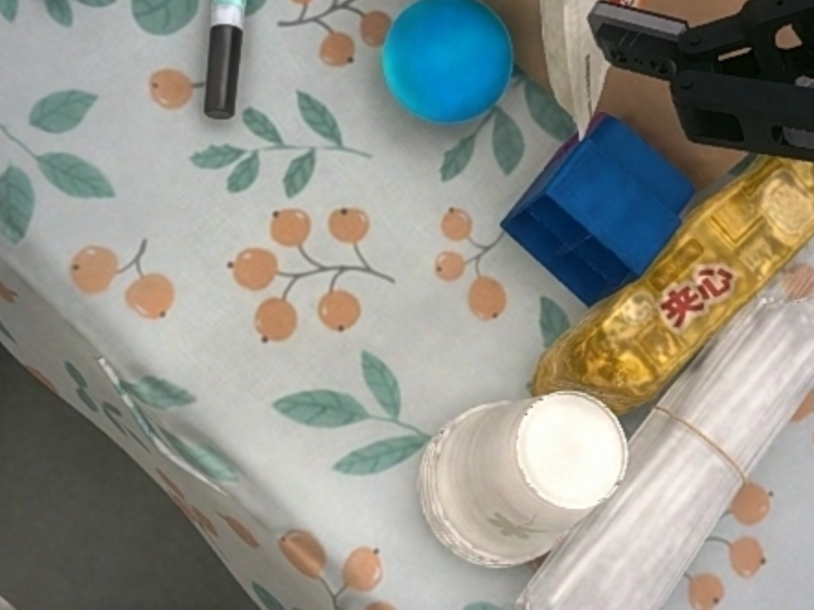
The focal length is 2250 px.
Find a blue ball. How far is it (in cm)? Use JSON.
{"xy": [463, 43], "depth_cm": 105.5}
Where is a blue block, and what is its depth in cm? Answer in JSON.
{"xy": [596, 190], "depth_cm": 105.7}
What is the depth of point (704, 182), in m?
1.100
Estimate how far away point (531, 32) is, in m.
1.095
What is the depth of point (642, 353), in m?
1.051
